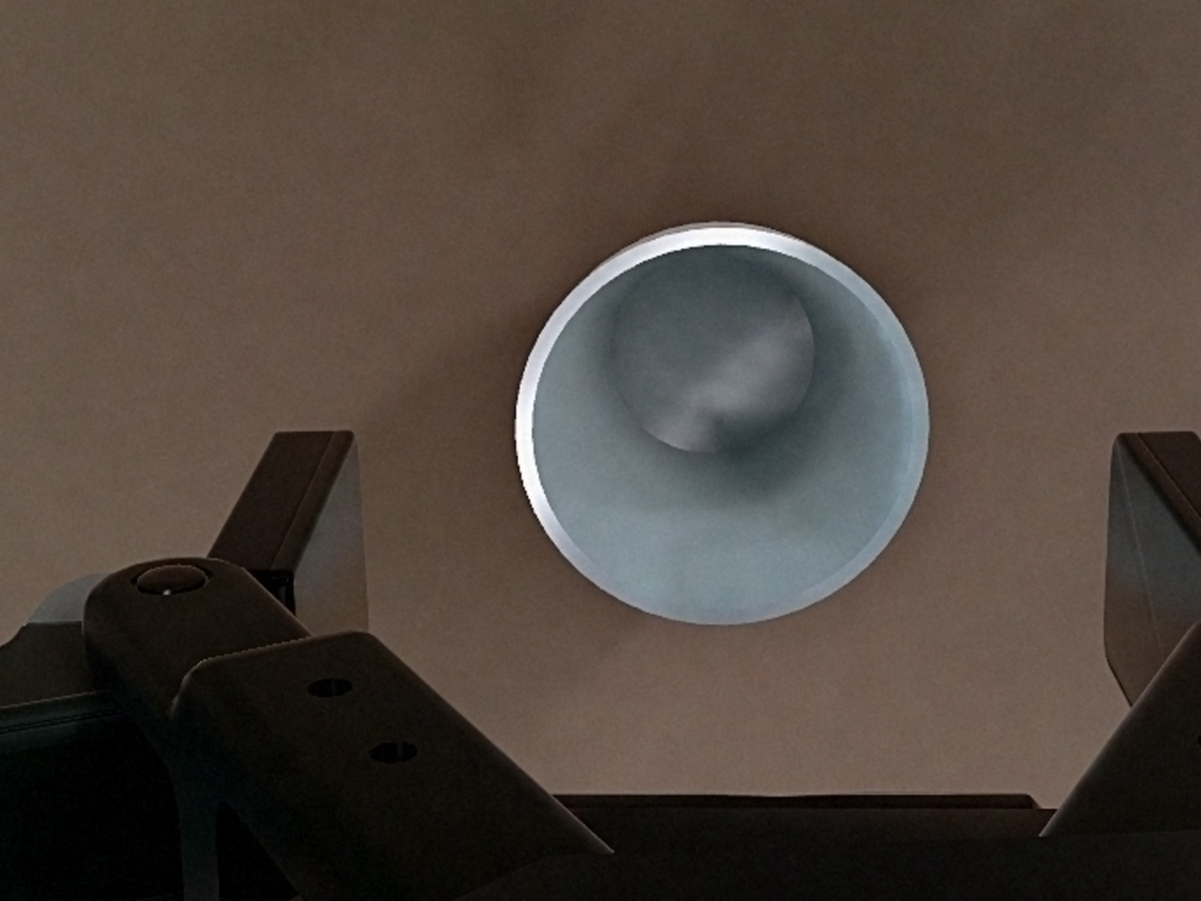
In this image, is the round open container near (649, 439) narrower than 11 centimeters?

Yes.

